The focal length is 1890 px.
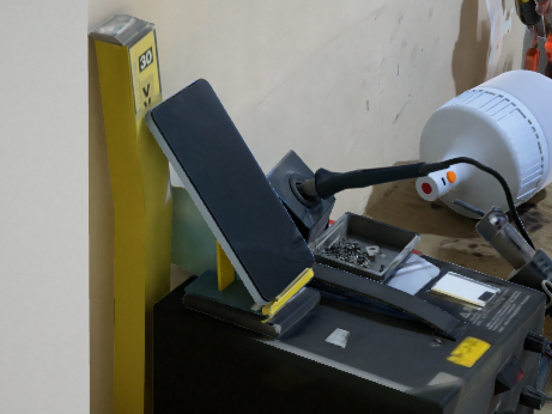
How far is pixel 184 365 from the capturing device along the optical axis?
4.919 feet

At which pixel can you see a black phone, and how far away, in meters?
(249,231), 1.461 meters

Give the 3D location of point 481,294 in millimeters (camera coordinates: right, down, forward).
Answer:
(166, 71, 1523)

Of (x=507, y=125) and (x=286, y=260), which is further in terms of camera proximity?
(x=507, y=125)

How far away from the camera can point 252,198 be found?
147.6 centimetres

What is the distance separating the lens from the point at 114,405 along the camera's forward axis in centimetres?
156.1

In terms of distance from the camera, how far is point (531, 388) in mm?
1542

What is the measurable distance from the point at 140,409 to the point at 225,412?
86 mm

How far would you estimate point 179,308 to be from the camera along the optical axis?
148.9 centimetres

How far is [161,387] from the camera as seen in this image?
152.3cm

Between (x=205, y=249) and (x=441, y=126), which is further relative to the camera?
(x=441, y=126)

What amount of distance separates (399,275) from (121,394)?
247 mm

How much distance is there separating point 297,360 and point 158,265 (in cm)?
14.7

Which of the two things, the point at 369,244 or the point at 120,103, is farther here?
the point at 369,244

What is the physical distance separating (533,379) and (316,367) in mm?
227

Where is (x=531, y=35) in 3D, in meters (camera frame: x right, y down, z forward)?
(0.283, -0.191, 2.099)

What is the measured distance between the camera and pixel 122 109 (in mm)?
1424

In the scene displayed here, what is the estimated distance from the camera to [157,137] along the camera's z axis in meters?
1.431
